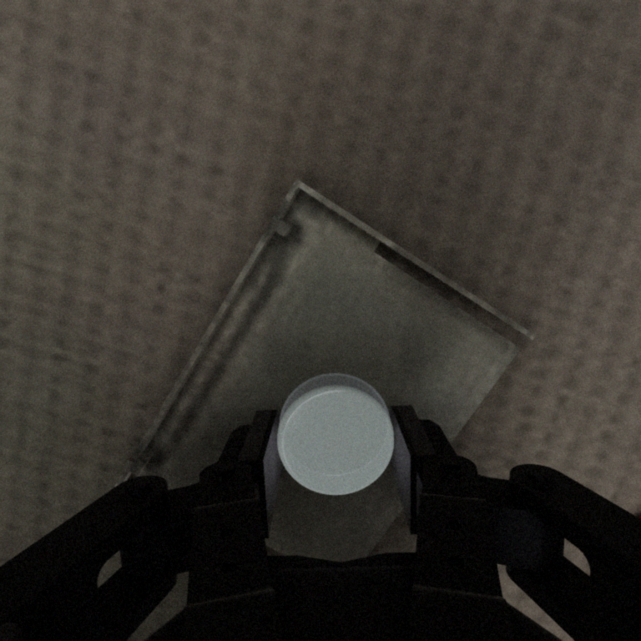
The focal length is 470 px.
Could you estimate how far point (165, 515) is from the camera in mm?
103

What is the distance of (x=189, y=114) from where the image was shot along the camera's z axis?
0.165 m

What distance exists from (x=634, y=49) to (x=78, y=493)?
0.265 metres

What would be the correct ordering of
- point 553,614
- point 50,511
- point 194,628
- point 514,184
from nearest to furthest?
point 194,628 → point 553,614 → point 514,184 → point 50,511

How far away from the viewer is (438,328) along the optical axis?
6.93 inches

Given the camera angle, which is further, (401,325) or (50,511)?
(50,511)

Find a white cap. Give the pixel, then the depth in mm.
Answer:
(317, 426), 145 mm

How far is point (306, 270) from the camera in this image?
6.79 inches

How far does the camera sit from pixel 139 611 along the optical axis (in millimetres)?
98

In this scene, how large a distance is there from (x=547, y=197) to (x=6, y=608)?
0.184 metres

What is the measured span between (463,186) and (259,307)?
86 mm

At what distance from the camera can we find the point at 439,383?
0.180 m

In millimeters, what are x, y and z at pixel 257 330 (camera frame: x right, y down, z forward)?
(-24, 4, 177)

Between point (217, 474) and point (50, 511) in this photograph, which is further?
point (50, 511)

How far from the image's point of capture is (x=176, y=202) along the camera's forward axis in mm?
171

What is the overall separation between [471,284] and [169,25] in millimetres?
139

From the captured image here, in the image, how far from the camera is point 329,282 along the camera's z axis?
17.3 cm

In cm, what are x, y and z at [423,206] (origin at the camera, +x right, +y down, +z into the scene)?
(3.7, -4.1, 17.0)
